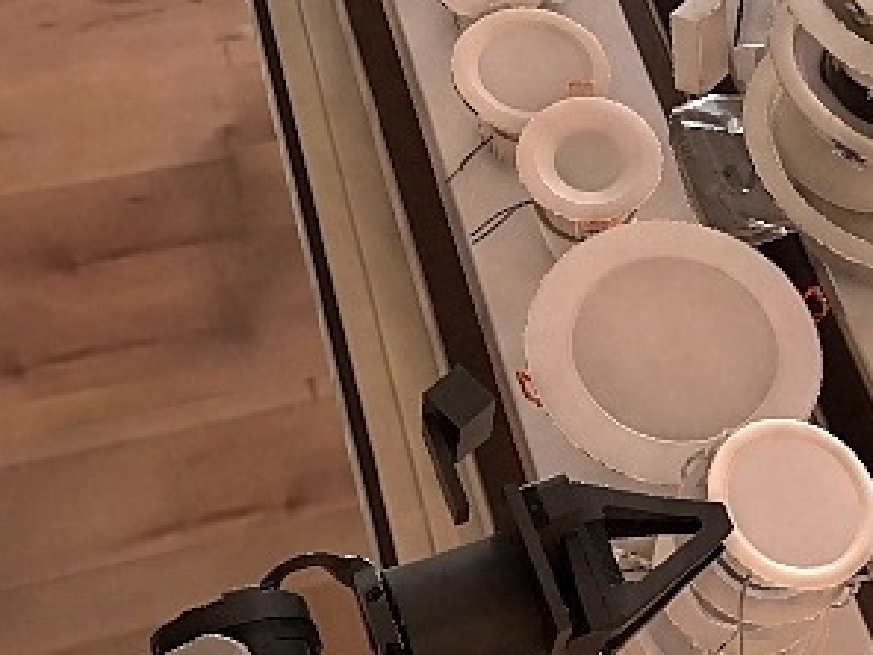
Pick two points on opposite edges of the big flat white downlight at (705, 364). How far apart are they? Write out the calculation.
Real span ≈ 17.3 cm
Edge pixels: (531, 306), (816, 401)
Apparent span = √((816 − 531)² + (401 − 306)²) = 300 px
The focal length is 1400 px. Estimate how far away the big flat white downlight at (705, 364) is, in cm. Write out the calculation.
Depth = focal length × real span ÷ apparent span = 1400 × 17.3 ÷ 300 = 80.7 cm
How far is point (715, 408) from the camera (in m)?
0.795
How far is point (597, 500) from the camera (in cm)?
60.8
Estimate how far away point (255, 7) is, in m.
1.118
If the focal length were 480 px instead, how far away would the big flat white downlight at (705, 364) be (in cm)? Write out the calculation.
Depth = focal length × real span ÷ apparent span = 480 × 17.3 ÷ 300 = 27.7 cm
